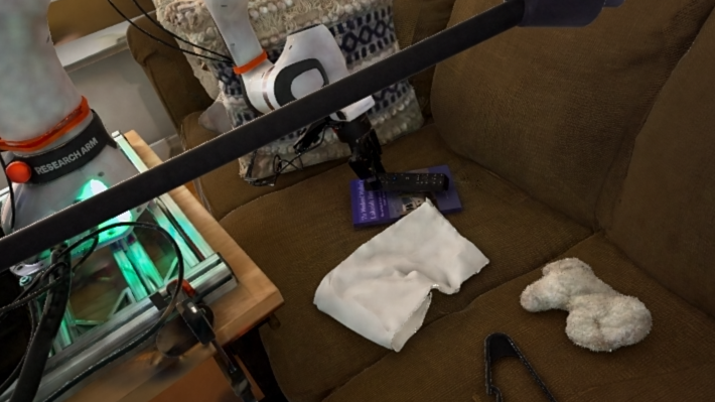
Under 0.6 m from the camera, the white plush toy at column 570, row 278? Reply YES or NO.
NO

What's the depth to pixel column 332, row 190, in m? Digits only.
1.204

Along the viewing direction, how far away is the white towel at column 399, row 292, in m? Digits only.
0.875

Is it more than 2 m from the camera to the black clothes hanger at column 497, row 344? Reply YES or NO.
NO

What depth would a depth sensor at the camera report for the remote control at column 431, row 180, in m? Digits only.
1.102

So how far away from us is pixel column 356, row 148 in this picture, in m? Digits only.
1.056

